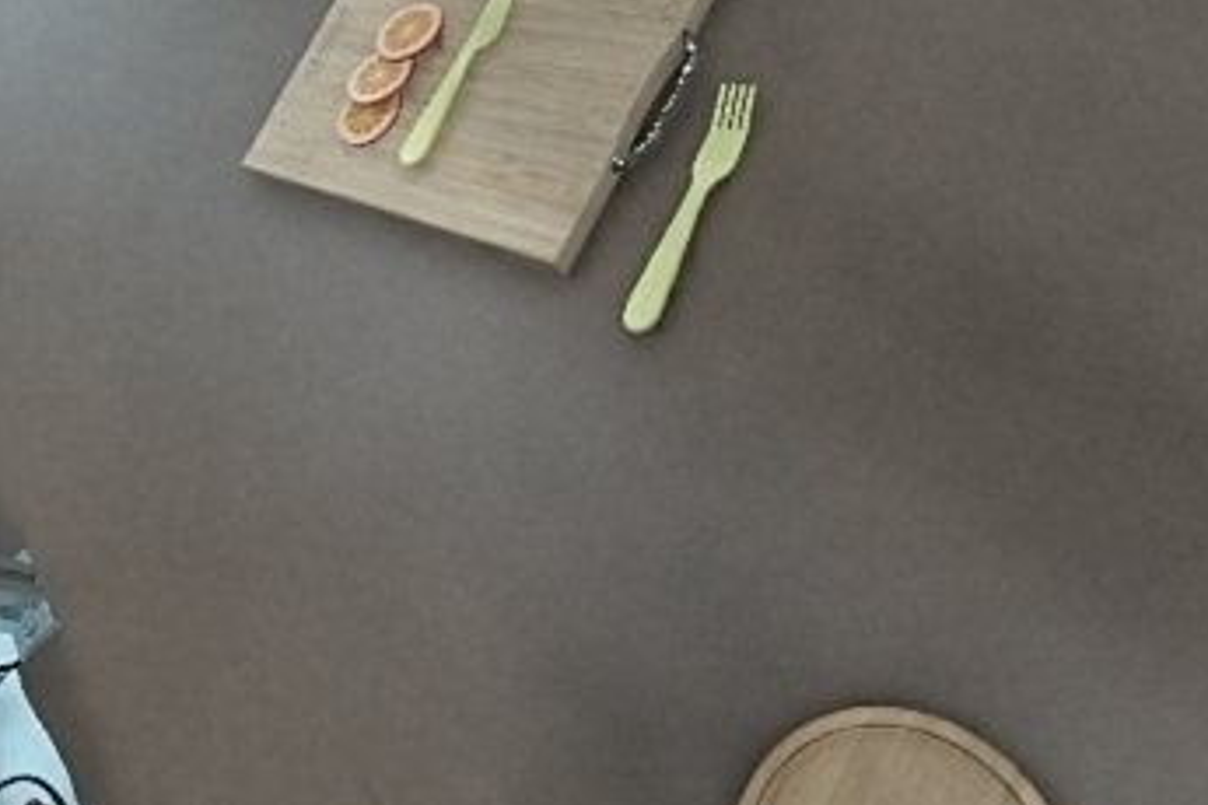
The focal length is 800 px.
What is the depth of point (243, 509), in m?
0.553
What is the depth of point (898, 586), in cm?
36.7
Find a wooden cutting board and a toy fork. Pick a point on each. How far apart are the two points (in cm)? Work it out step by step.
Wooden cutting board: pixel (589, 82), depth: about 50.6 cm
Toy fork: pixel (656, 285), depth: about 45.5 cm
Difference across the image: about 14.8 cm
Depth difference = 50.6 - 45.5 = 5.1 cm
Distance = sqrt(difference across the image^2 + depth difference^2) = sqrt(14.8^2 + 5.1^2) = 15.7 cm
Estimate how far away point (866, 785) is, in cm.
34.1
